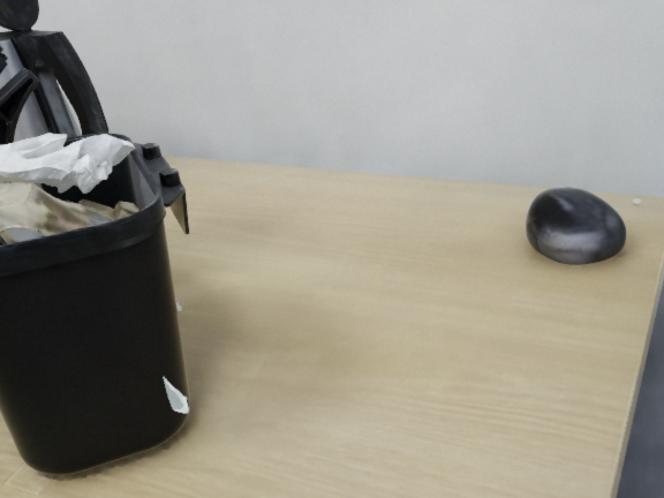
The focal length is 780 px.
> Distance from the white crumpled paper at x=54, y=161 to the point at x=164, y=369 (mm)?
Roughly 144 mm.
> Which is the far one, the point at x=241, y=98 or the white crumpled paper at x=54, y=161?
The point at x=241, y=98.
> Between the point at x=399, y=345 and the point at x=602, y=475, which is at greater depth?
The point at x=399, y=345.
> What's nearer the camera in this picture, the point at x=568, y=75 or the point at x=164, y=369?
The point at x=164, y=369.
> Which sits in front relative to the camera, the point at x=138, y=99 or the point at x=2, y=451?
The point at x=2, y=451.
